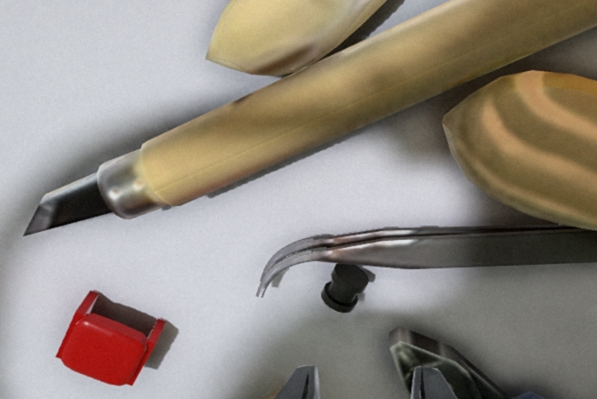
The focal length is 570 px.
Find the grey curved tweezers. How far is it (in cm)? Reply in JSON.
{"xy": [487, 251], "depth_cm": 11.1}
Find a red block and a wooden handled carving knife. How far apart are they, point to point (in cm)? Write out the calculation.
Red block: pixel (96, 339), depth: about 11.4 cm
Wooden handled carving knife: pixel (305, 100), depth: about 8.8 cm
Offset in the image plane: about 6.2 cm
Depth offset = 11.4 - 8.8 = 2.6 cm
Straight-line distance = sqrt(offset in the image plane^2 + depth offset^2) = sqrt(6.2^2 + 2.6^2) = 6.7 cm
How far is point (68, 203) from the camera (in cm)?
10.1
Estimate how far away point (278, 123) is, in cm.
8.9
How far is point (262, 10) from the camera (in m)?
0.08
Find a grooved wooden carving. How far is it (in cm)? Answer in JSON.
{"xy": [492, 133], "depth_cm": 8.8}
